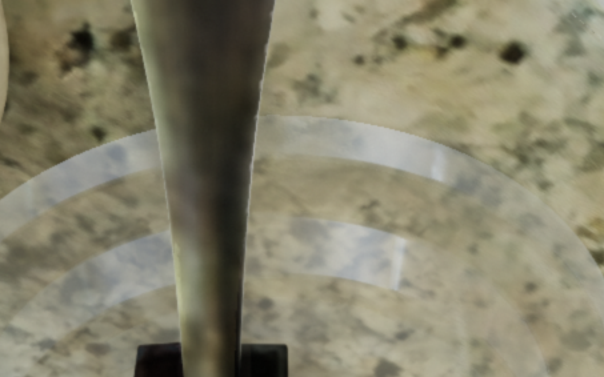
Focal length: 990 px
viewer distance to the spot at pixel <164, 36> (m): 0.084
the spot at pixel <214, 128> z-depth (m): 0.090
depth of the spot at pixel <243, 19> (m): 0.083
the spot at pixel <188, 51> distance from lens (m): 0.084
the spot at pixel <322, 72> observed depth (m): 0.241
